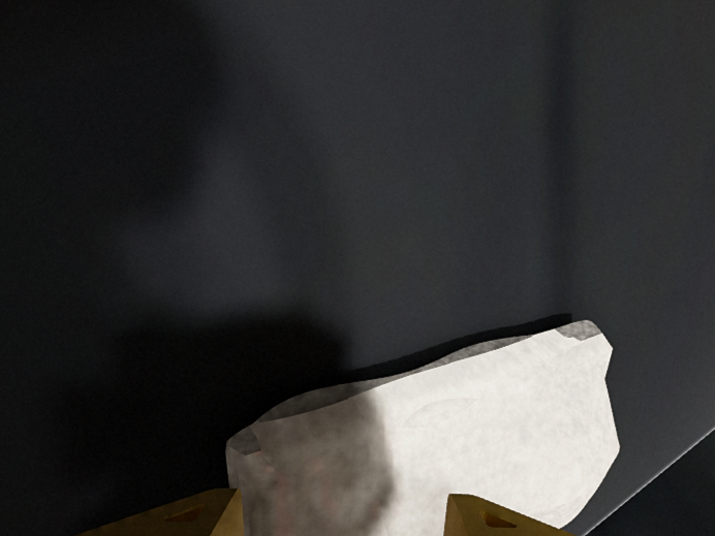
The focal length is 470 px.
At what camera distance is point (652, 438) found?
25.0cm

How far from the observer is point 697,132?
17.0 cm

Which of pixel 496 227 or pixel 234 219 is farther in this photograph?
pixel 496 227

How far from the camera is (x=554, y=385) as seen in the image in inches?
5.72

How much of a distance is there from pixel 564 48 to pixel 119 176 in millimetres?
117

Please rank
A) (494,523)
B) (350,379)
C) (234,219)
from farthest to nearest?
(350,379) → (234,219) → (494,523)

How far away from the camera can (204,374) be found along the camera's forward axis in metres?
0.116

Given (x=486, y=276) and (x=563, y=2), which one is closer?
(x=563, y=2)

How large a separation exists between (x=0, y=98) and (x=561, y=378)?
155mm

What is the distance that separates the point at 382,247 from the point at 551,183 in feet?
0.198

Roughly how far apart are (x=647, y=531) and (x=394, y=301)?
250 millimetres

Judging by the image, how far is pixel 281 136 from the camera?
0.104m

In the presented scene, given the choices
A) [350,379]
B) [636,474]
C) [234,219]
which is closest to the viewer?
[234,219]

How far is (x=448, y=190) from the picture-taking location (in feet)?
0.424

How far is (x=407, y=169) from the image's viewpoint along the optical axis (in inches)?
4.77

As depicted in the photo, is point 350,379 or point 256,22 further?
point 350,379

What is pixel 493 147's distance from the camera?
0.131 metres

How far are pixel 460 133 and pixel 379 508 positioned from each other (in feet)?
0.321

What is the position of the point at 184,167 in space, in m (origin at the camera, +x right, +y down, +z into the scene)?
(-0.035, -0.020, 0.097)

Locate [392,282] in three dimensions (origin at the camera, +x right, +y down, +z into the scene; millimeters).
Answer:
(10, 4, 132)

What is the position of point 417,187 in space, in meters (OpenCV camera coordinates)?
(0.016, -0.021, 0.124)

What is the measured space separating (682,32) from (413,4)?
0.325 feet

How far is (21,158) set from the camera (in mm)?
85
